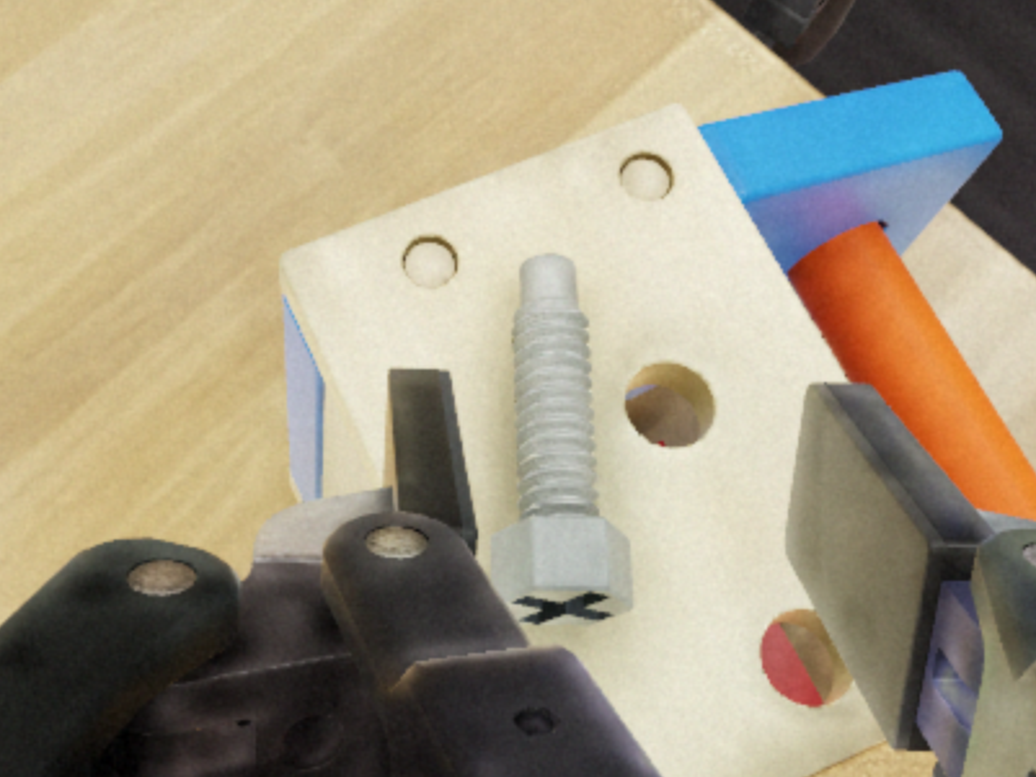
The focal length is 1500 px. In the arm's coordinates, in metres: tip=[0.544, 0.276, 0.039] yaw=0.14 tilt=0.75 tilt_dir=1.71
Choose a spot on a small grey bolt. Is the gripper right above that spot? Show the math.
Small grey bolt: pixel (549, 347)
Going straight down, the gripper lands at: (574, 523)
Gap right in the picture: about -0.002 m
Gap up in the picture: about 0.027 m
Picture right, in the arm's axes = (cos(yaw), sin(yaw)) = (cos(0.14), sin(0.14)) = (0.990, 0.140)
Picture up, in the arm's axes = (-sin(yaw), cos(yaw)) = (-0.140, 0.990)
Move = gap right * picture right + gap up * picture up = -0.002 * (0.990, 0.140) + 0.027 * (-0.140, 0.990) = (-0.006, 0.026) m
Target = tip + move = (0.544, 0.276) + (-0.006, 0.026) = (0.538, 0.302) m
Length of the move = sqrt((-0.006)^2 + 0.026^2) = 0.027 m
Lined up (within 0.02 m)? 0.027 >= 0.02, so no
